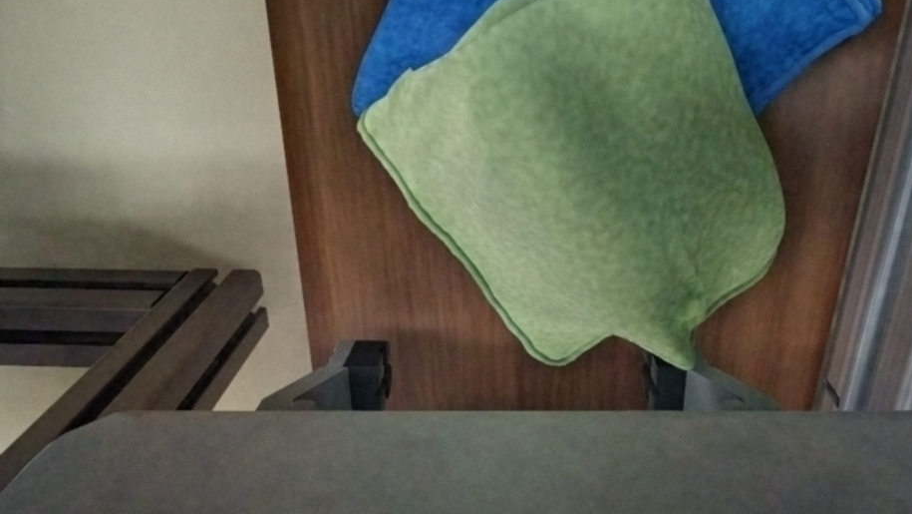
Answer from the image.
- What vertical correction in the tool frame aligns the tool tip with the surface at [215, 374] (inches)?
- Looks like 2.6 inches down.
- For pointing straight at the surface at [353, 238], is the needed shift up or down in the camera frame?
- In the picture, up.
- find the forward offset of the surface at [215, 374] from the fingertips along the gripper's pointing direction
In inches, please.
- 3.6 inches forward.
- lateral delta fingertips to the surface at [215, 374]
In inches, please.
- Roughly 5.7 inches to the left for the surface at [215, 374].
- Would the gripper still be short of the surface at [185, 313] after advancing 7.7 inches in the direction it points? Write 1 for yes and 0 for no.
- 0
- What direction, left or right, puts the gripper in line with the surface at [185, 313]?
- My answer: left.
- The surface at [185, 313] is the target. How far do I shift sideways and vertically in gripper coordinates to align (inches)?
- To center the surface at [185, 313] on the tool axis, the gripper moves 6.7 inches to the left and 1.9 inches down.
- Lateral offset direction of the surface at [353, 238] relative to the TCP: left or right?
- left
